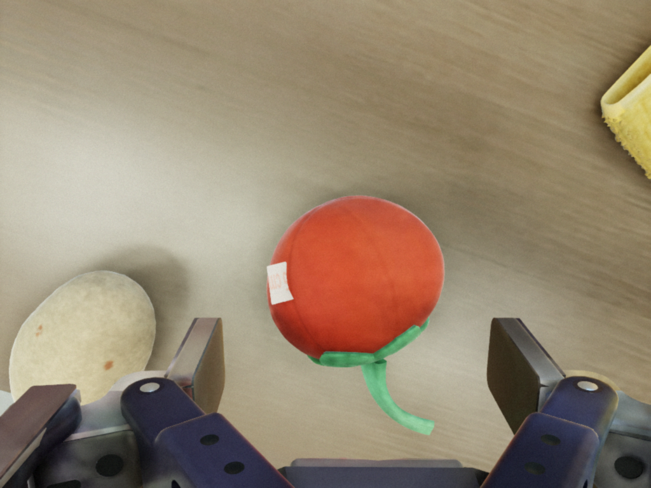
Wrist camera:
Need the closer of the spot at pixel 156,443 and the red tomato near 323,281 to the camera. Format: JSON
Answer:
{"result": "spot at pixel 156,443"}
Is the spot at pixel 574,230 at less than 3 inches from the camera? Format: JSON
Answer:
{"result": false}
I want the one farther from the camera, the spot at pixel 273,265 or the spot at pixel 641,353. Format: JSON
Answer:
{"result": "spot at pixel 641,353"}
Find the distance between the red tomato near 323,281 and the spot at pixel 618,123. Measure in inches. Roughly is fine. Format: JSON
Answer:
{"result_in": 4}
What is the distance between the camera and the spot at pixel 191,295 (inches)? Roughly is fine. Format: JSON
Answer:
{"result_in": 8}
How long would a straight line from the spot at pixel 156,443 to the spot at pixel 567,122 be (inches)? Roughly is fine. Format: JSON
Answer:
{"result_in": 6}
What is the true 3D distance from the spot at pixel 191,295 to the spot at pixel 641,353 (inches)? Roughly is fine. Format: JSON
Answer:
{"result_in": 7}
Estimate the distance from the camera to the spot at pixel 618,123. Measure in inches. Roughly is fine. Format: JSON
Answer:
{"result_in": 7}
